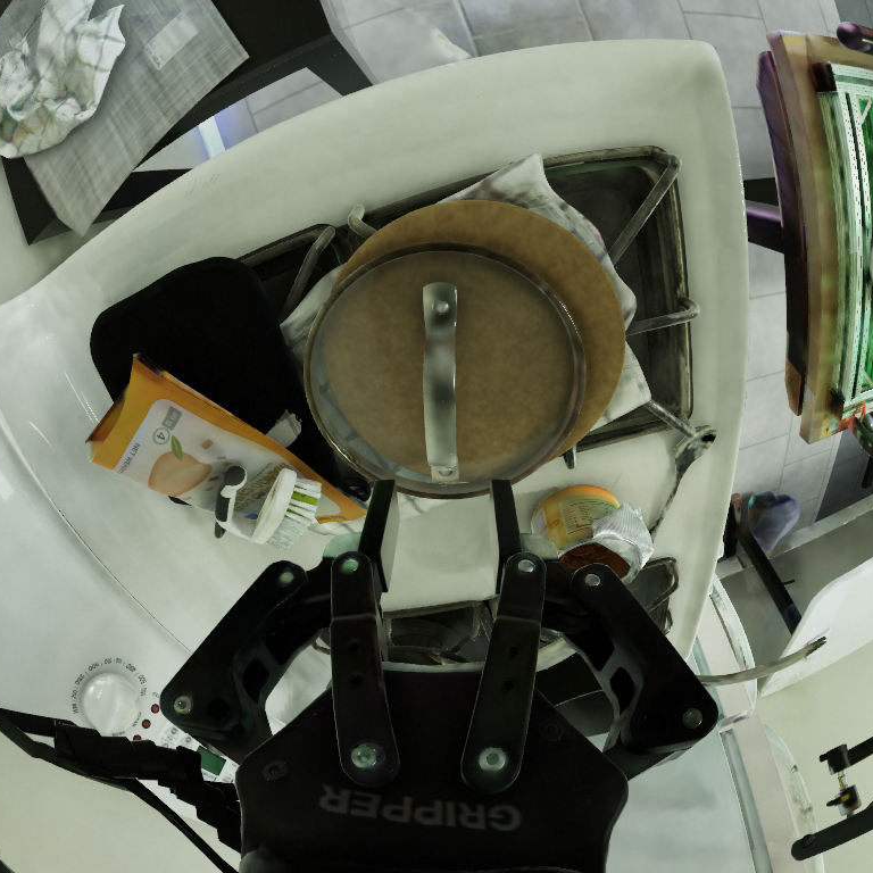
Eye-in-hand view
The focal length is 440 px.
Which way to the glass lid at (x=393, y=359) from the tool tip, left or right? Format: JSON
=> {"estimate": "left"}
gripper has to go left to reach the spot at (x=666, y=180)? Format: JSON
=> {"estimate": false}
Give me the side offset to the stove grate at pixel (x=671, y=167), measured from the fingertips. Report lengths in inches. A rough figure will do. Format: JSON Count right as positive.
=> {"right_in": 5}
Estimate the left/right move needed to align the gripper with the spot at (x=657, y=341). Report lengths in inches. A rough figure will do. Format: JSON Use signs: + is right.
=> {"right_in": 6}
